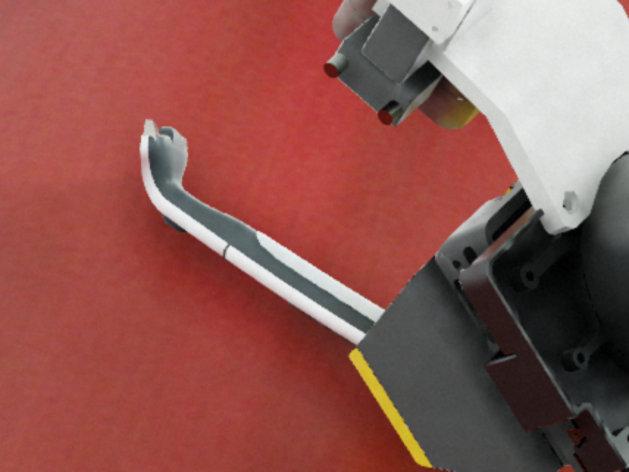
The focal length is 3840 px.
I'd like the distance from the camera to the point at (290, 138). Give it in mm. Reply in plain English. Answer: Around 1045 millimetres.
Which object lies further away from the lens, the point at (324, 212) or the point at (554, 281)? Reply in plain English. Answer: The farther one is the point at (324, 212).
Please compute the straight-line distance between the razor handle @ (354, 312) and the point at (324, 212). Give it in mm. Reply in plain English. Answer: 60 millimetres or so.
Tell me how far into the scene the razor handle @ (354, 312) sits, measured from the camera. Give it in mm. Reply in plain English. Answer: Roughly 973 millimetres from the viewpoint.
